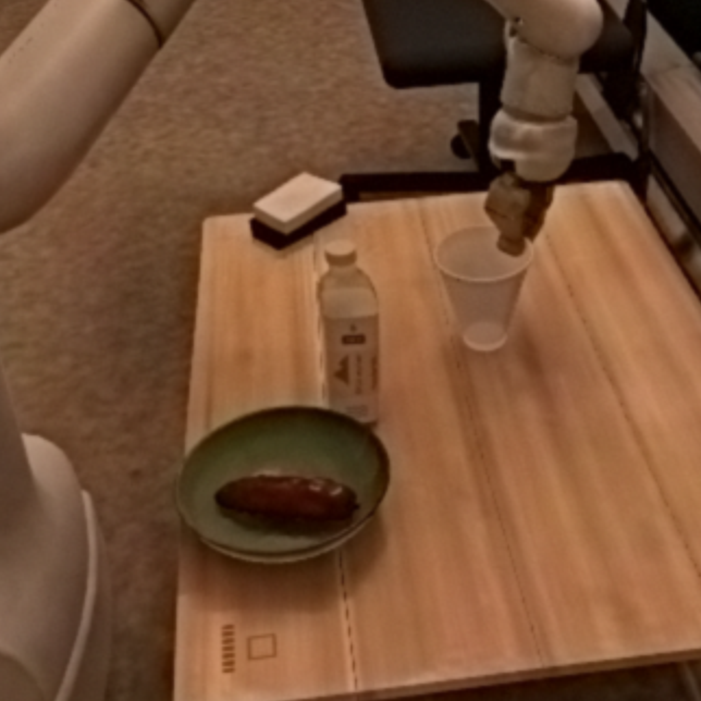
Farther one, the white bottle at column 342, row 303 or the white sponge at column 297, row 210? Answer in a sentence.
Ranking the white bottle at column 342, row 303 and the white sponge at column 297, row 210 by depth, the farther comes out as the white sponge.

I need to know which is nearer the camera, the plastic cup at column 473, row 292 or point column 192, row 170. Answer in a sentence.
Between the plastic cup at column 473, row 292 and point column 192, row 170, the one that comes first in depth is the plastic cup at column 473, row 292.

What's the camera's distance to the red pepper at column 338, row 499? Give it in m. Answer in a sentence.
Looking through the camera, the red pepper at column 338, row 499 is about 1.16 m away.

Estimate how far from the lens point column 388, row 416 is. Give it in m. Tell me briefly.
The depth of point column 388, row 416 is 1.32 m.

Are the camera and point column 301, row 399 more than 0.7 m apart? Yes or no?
yes

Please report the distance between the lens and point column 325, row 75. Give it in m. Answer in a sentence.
Point column 325, row 75 has a depth from the camera of 3.14 m.

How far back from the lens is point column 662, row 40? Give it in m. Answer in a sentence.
The z-distance from the camera to point column 662, row 40 is 2.22 m.

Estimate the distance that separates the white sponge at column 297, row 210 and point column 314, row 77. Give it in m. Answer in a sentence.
In the real scene, the white sponge at column 297, row 210 and point column 314, row 77 are separated by 1.63 m, point to point.

